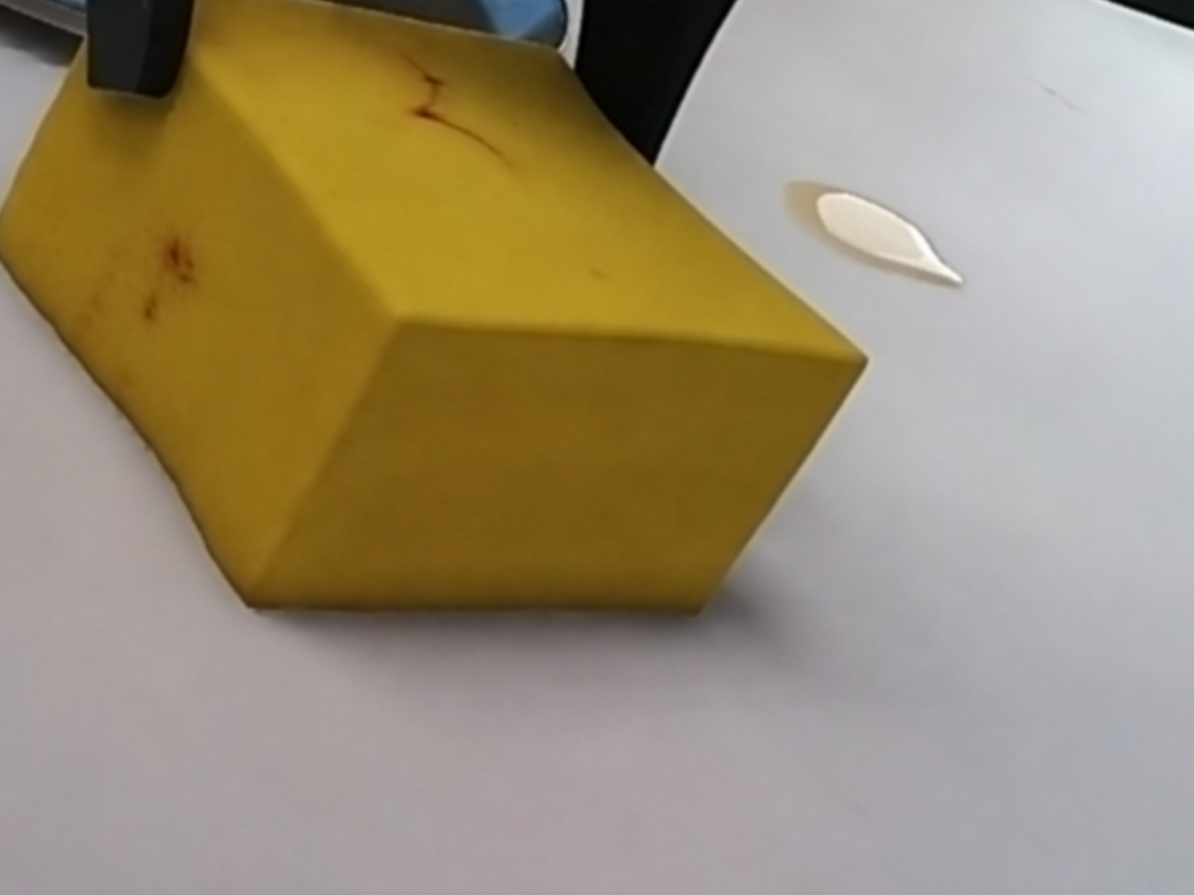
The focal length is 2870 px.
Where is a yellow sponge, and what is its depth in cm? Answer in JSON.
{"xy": [481, 332], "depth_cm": 45.9}
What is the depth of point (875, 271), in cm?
73.7
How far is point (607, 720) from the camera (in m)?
0.493
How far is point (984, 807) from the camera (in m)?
0.519
